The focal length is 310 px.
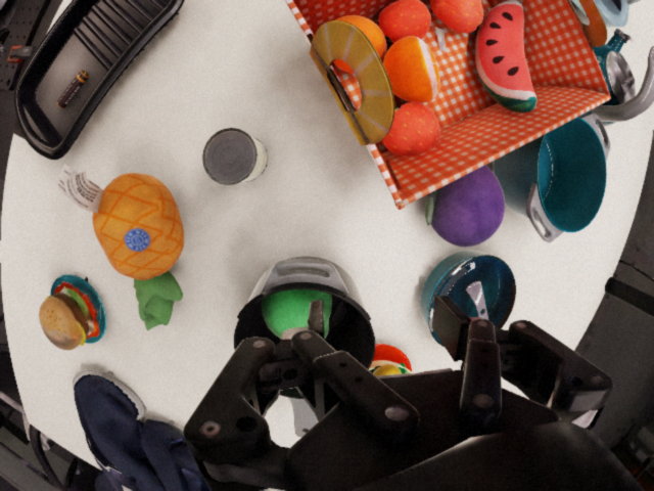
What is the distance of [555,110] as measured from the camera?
0.20 meters

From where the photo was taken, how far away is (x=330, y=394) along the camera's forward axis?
96 mm

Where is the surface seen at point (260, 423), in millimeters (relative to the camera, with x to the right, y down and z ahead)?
(-18, 48, 71)

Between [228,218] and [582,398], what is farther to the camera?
[228,218]

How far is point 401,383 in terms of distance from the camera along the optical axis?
0.09 metres

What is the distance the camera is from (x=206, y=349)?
322 mm

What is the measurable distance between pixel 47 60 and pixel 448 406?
48.7 cm

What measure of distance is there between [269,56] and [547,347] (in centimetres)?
30.7

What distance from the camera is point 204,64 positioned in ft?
0.81

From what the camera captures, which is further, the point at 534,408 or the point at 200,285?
the point at 200,285

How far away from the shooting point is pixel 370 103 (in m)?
0.16

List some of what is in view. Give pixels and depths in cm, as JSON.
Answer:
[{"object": "stuffed watermelon slice", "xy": [497, 64], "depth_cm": 21.5}, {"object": "stuffed pineapple", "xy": [154, 225], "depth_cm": 21.3}, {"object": "stuffed orange", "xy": [407, 60], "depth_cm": 19.8}, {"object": "toy hamburger", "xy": [63, 319], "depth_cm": 23.9}, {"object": "small tin can", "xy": [245, 164], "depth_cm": 21.8}]

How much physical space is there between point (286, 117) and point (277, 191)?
0.07 meters

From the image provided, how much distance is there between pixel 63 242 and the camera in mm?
278

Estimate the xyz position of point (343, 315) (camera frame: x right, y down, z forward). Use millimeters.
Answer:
(18, 73, 311)

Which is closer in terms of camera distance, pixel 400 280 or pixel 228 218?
pixel 228 218

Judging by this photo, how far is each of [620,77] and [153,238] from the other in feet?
1.69

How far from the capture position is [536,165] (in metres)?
0.21
